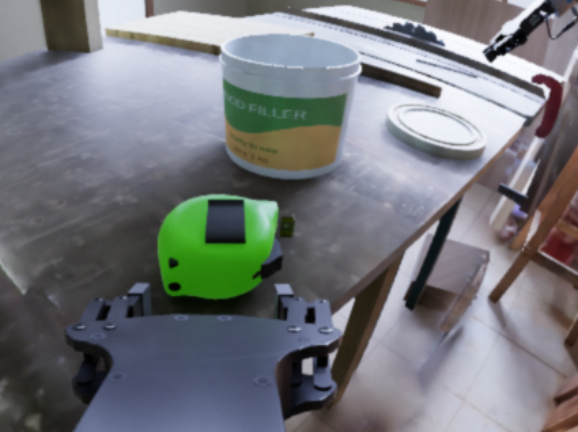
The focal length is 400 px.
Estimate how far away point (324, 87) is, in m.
0.259
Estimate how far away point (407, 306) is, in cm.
132.3
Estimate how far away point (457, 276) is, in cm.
127.8
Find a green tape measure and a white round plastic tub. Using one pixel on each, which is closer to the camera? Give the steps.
Green tape measure: at (207, 250), depth ≈ 19.6 cm
White round plastic tub: at (297, 76), depth ≈ 25.2 cm
Compare the depths: 19.6 < 25.2
Closer to the camera: green tape measure
